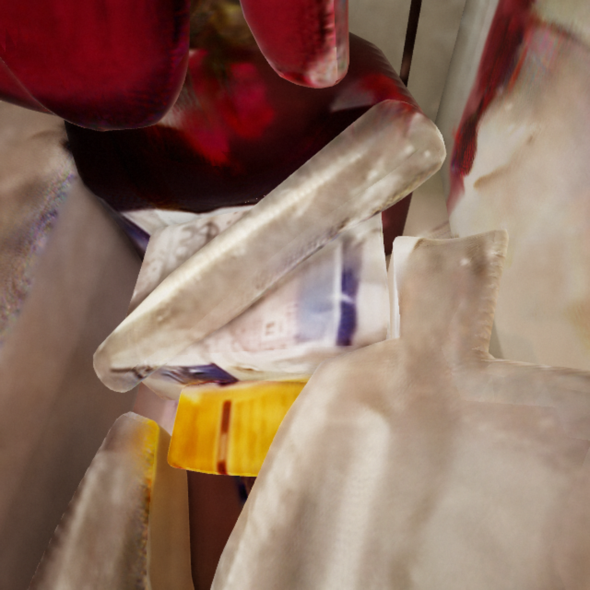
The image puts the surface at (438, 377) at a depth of 245 mm.
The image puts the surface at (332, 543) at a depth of 252 mm.
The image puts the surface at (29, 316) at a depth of 375 mm.
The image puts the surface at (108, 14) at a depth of 228 mm.
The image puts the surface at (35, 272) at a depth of 380 mm.
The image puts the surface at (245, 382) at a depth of 462 mm.
